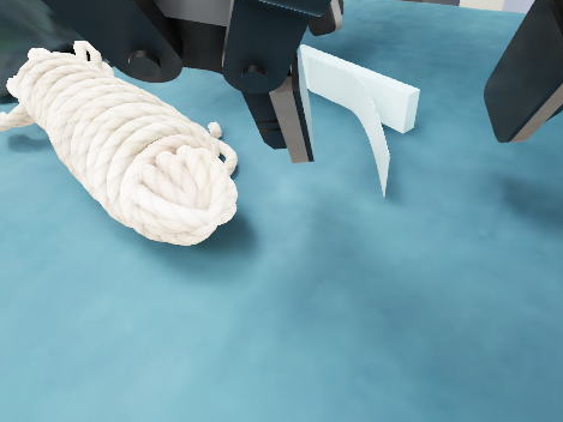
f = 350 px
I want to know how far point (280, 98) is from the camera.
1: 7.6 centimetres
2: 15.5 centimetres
1: 7.6 centimetres

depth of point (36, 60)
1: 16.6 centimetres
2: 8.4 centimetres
1: 16.6 centimetres

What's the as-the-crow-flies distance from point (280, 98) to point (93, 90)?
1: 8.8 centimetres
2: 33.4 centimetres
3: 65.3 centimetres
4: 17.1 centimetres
1: 8.8 centimetres

